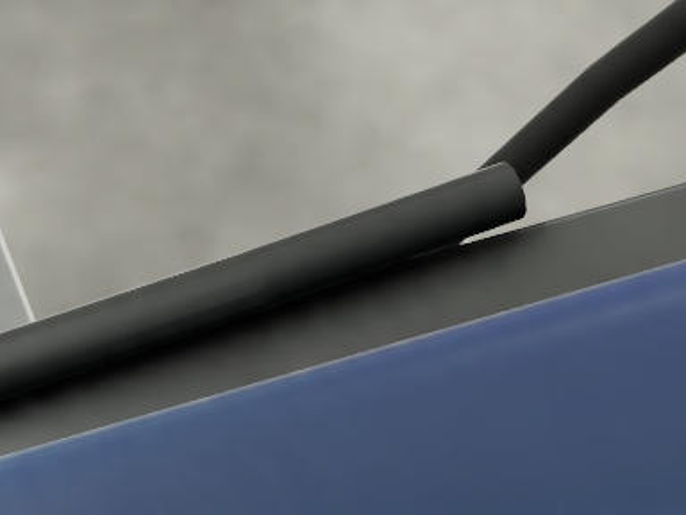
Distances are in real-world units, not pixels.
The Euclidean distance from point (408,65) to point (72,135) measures 0.3m.
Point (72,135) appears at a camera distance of 1.2m.
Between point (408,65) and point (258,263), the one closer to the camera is point (258,263).
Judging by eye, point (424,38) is 1.3m from the camera.
